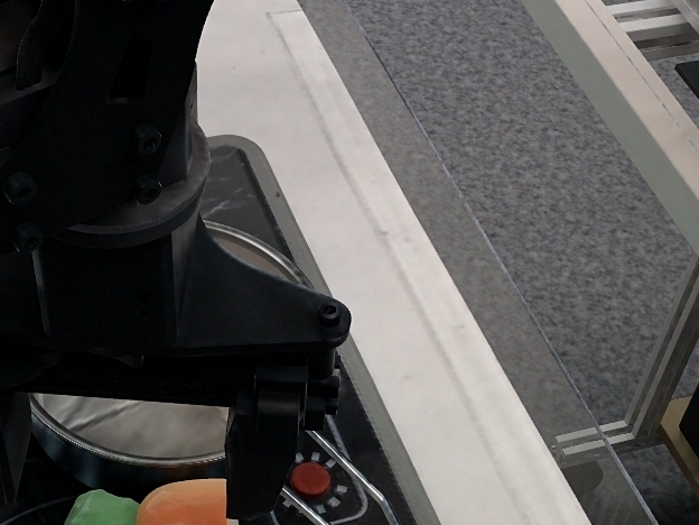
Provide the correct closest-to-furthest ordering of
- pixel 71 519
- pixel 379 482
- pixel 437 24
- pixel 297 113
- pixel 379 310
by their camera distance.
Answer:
pixel 71 519 → pixel 379 482 → pixel 379 310 → pixel 297 113 → pixel 437 24

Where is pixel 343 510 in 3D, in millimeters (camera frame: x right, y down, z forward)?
(-2, 73, 421)

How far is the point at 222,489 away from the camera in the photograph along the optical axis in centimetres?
37.6

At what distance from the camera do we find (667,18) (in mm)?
651

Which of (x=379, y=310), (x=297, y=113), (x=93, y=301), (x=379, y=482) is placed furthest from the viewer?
(x=297, y=113)

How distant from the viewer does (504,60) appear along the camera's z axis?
164.3 cm

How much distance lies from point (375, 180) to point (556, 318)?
869 mm

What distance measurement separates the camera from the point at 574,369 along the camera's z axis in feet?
4.37

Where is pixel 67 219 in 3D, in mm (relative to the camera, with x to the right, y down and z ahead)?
(-50, -8, 250)

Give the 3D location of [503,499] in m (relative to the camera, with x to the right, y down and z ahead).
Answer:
(0.047, 0.072, 0.436)

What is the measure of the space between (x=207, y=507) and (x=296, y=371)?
7.3 cm

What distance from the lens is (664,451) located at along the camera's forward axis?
4.189 ft

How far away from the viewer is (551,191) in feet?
4.91

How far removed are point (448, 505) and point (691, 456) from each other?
77.6cm

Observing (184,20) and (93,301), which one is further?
(93,301)

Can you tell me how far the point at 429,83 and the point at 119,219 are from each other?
4.438 ft

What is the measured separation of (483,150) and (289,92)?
98.7 centimetres

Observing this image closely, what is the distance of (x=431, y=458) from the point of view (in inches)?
17.48

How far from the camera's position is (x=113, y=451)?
39.1 cm

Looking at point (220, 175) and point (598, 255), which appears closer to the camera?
point (220, 175)

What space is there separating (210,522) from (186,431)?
6.8cm

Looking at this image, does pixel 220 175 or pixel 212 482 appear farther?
pixel 220 175

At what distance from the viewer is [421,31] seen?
1663mm
